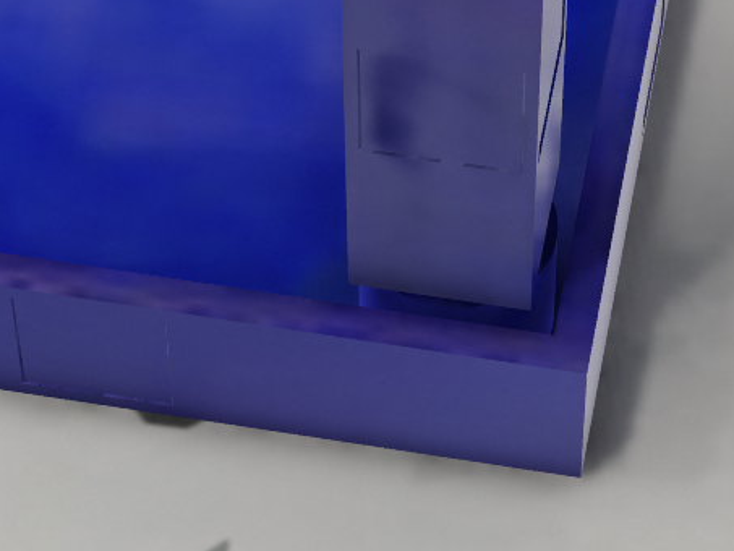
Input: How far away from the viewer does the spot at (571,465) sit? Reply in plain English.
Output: The depth is 67.9 cm.
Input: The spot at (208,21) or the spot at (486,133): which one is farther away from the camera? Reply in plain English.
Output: The spot at (208,21) is more distant.
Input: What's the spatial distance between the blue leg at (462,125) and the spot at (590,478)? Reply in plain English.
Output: Estimated: 8.3 cm.
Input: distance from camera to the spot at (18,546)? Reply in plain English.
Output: 67.5 cm, roughly.
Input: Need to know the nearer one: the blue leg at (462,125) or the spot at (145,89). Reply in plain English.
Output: I'd say the blue leg at (462,125).
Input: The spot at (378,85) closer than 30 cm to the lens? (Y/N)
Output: N.
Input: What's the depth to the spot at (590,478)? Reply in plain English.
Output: Maybe 68.1 cm.
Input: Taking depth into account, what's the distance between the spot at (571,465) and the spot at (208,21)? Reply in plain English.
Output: Around 10.9 cm.
